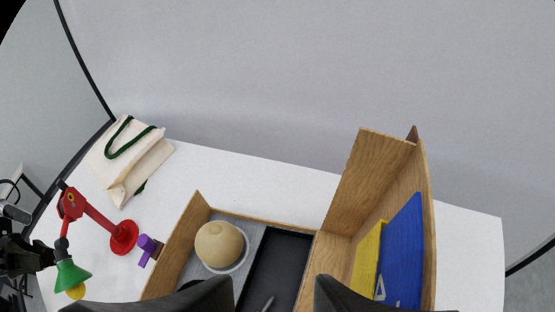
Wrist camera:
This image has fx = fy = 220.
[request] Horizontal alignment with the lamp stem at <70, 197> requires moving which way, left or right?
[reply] Left.
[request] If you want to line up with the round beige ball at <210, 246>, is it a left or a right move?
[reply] Left.
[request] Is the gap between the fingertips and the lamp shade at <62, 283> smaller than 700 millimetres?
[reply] Yep.
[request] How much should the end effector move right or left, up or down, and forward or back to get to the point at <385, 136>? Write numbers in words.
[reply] Seventy-seven millimetres right, eighty-three millimetres up, fifty-six millimetres forward.
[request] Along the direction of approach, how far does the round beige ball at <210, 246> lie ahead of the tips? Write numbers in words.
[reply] One hundred sixty-seven millimetres.
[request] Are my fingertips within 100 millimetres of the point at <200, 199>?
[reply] Nope.
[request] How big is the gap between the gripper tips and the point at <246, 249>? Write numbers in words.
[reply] Two hundred twenty-one millimetres.
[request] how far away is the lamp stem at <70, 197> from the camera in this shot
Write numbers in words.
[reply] Two hundred forty-one millimetres.
